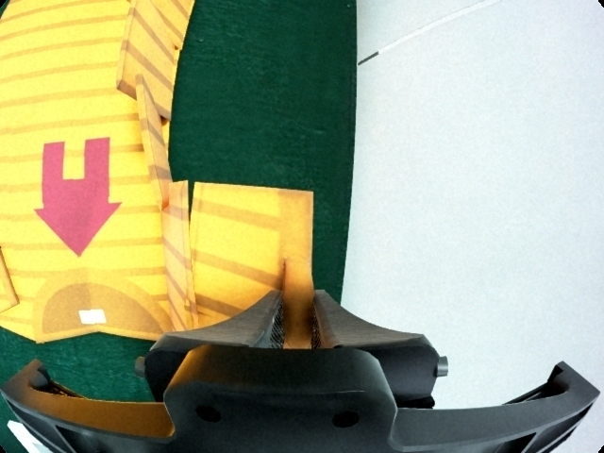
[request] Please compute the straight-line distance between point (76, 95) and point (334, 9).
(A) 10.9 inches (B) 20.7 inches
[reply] A
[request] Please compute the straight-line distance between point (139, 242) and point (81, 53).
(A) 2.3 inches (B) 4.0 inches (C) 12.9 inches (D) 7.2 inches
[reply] D
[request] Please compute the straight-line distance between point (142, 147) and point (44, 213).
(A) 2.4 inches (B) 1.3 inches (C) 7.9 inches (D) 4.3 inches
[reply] D
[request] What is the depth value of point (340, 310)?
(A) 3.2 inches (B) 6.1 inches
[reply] A
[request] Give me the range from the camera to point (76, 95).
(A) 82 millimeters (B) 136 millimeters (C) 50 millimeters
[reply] B
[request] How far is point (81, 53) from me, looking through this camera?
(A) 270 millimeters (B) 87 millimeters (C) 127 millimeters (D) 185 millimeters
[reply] C
